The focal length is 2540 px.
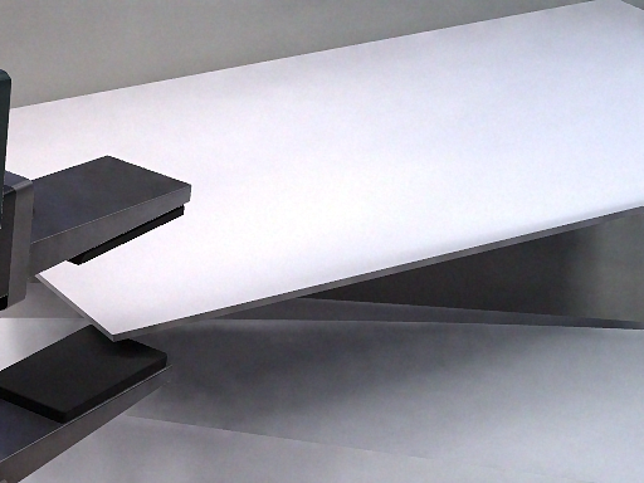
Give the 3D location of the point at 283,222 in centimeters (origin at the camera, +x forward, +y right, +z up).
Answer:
(65.1, -1.0, 0.5)

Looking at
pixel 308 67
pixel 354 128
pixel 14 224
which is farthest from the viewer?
pixel 308 67

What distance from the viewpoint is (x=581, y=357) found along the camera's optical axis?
2.118 feet

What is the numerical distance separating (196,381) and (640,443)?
111 mm

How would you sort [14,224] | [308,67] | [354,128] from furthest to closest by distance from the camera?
[308,67]
[354,128]
[14,224]

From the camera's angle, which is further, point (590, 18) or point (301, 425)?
point (590, 18)

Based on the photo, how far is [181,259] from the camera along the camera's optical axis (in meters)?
0.631

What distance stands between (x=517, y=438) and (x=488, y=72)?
175 millimetres

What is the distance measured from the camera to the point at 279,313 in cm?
71.0

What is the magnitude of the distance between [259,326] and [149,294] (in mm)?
48

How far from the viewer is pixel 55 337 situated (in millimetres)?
643

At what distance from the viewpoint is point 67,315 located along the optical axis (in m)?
0.706

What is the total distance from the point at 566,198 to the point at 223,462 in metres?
0.112

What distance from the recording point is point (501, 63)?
0.777m

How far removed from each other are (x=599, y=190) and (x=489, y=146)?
55mm

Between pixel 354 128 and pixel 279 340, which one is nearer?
pixel 279 340

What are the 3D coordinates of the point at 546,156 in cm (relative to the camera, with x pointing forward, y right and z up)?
(68.1, 6.0, 2.3)

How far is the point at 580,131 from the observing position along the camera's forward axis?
70.0 cm

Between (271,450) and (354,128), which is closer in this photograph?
(271,450)

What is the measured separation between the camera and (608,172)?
0.661 meters

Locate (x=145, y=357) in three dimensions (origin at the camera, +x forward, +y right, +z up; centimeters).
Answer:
(58.8, -4.1, -2.7)

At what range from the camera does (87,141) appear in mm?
744

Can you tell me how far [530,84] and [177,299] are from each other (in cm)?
18.6
